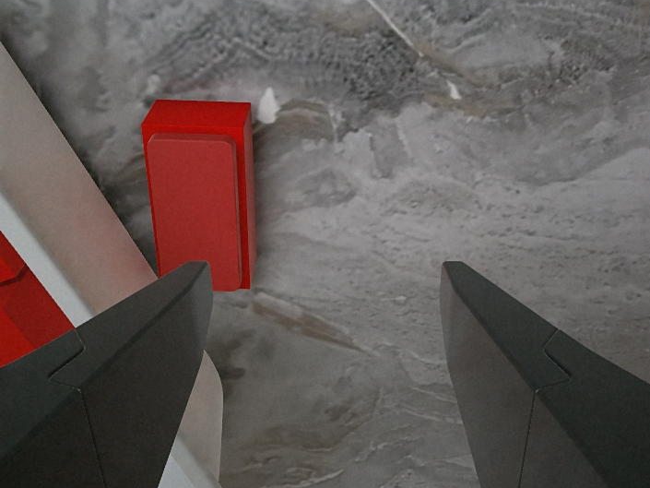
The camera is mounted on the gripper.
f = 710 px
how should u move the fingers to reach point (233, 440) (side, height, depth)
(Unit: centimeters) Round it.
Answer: left: 5, down: 17, forward: 10
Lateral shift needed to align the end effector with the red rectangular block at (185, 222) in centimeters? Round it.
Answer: left: 5
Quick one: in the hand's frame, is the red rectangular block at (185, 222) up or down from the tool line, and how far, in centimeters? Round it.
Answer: down: 4
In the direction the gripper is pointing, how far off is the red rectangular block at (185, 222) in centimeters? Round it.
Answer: 8
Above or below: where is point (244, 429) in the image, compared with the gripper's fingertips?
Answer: below
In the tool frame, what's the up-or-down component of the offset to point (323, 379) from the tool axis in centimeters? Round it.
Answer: down: 14
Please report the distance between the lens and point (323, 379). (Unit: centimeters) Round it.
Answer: 30
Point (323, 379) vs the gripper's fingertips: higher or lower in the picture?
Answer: lower
